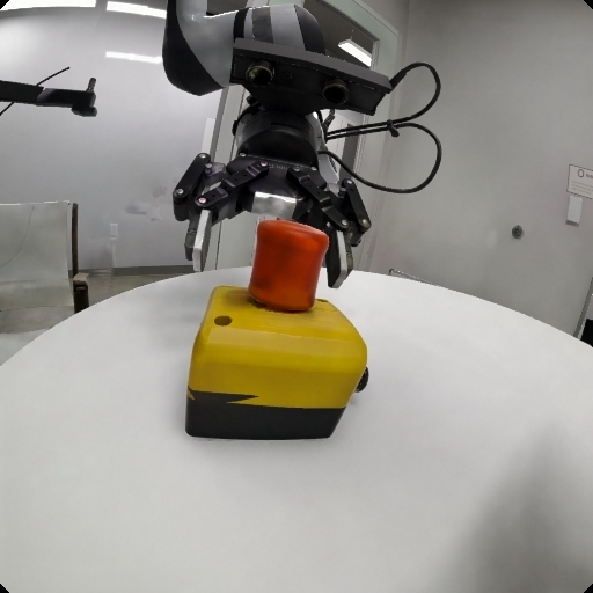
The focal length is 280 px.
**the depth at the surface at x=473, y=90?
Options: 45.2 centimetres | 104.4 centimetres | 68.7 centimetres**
104.4 centimetres

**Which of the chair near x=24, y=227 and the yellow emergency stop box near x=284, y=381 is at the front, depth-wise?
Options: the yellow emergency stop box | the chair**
the yellow emergency stop box

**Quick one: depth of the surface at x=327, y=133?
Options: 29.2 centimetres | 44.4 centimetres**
29.2 centimetres

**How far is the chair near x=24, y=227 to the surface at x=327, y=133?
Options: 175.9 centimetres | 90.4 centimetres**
90.4 centimetres

